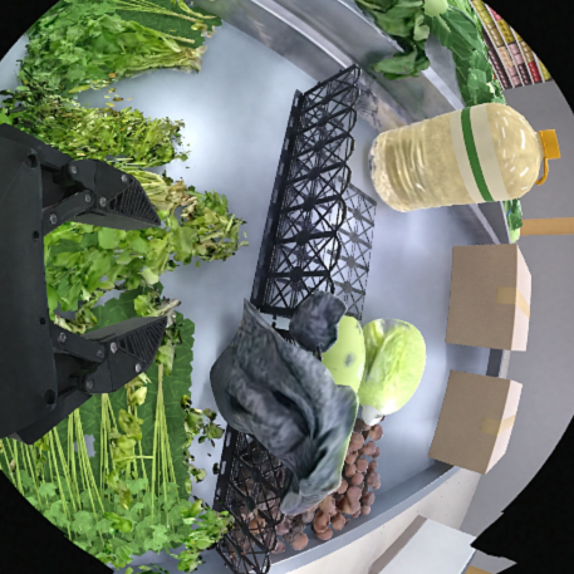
the black plastic lattice divider near (290, 156) or the spot at (553, 498) nearer to camera
Answer: Of the black plastic lattice divider near (290, 156) and the spot at (553, 498), the camera is closer to the spot at (553, 498).
the oil bottle near (462, 156) or the cilantro plant near (102, 34) nearer to camera
Answer: Of the oil bottle near (462, 156) and the cilantro plant near (102, 34), the camera is closer to the cilantro plant.
the spot at (117, 383) or the spot at (187, 185) nearer to camera
Answer: Of the spot at (117, 383) and the spot at (187, 185), the camera is closer to the spot at (117, 383).
the spot at (244, 508) or the dark grey cloth near (287, 413) nearer to camera
Answer: Of the spot at (244, 508) and the dark grey cloth near (287, 413), the camera is closer to the dark grey cloth near (287, 413).
How much distance separates the camera from the spot at (312, 302)? No need to be exact.
Answer: The spot at (312, 302) is at a depth of 0.30 m.
